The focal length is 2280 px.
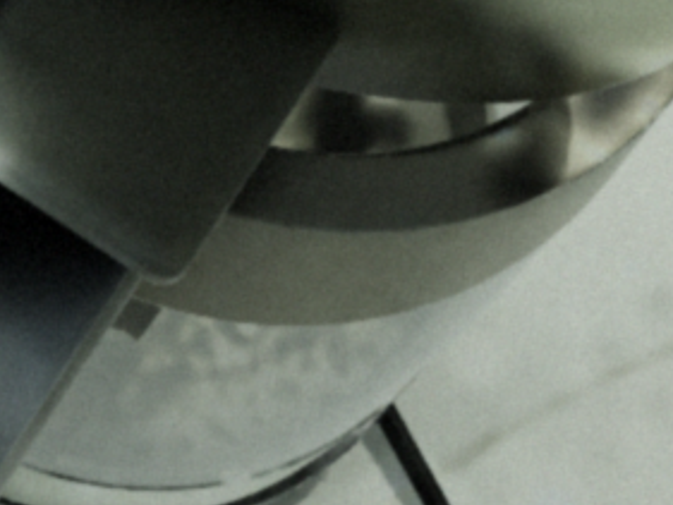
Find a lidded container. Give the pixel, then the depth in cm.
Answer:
[159,96], 29.0 cm

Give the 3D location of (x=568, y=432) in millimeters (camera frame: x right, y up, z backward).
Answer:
(56, -44, -553)

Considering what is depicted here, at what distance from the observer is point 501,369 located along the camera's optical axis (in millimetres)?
553

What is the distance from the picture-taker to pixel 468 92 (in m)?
0.310

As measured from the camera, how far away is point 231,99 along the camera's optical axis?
29.2 cm

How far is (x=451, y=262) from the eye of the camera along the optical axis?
1.055 ft

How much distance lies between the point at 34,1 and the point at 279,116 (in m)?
0.035

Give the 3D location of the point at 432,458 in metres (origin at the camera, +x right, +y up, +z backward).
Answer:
(0.023, -0.049, -0.544)

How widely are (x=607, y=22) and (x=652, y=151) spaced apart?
294 mm

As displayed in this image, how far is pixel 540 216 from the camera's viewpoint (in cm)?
32.0

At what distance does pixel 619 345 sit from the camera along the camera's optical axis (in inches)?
22.07

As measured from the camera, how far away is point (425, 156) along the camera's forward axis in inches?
11.96

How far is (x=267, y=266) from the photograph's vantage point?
31.2 cm
